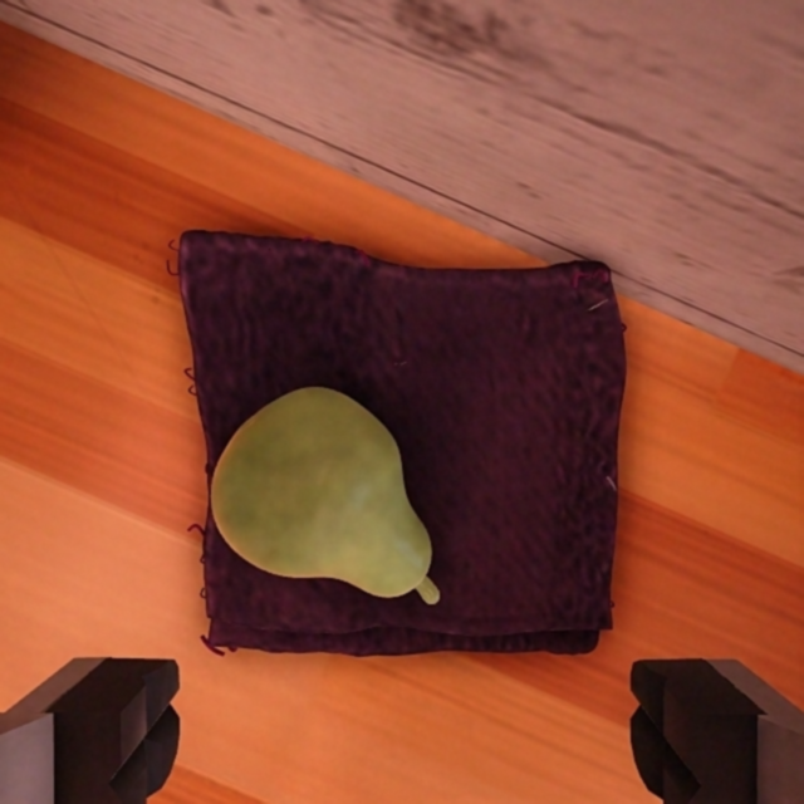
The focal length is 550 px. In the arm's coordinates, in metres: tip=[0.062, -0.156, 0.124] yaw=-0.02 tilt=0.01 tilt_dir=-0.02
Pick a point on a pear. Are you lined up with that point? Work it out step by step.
Pear: pixel (274, 481)
Spot straight below the gripper: (403, 589)
Gap right in the image ≈ -0.023 m
Gap up in the image ≈ 0.034 m
Image right, in the arm's axes = (cos(yaw), sin(yaw)) = (cos(-0.02), sin(-0.02)) = (1.000, -0.020)
Image up, in the arm's axes = (-sin(yaw), cos(yaw)) = (0.020, 1.000)
Move = gap right × image right + gap up × image up = -0.023 × (1.000, -0.020) + 0.034 × (0.020, 1.000) = (-0.022, 0.034) m
Goal = tip + move = (0.062, -0.156) + (-0.022, 0.034) = (0.040, -0.122) m
Length of the move = √((-0.022)² + 0.034²) = 0.040 m
Lined up (within 0.02 m)? 0.040 ≥ 0.02, so no
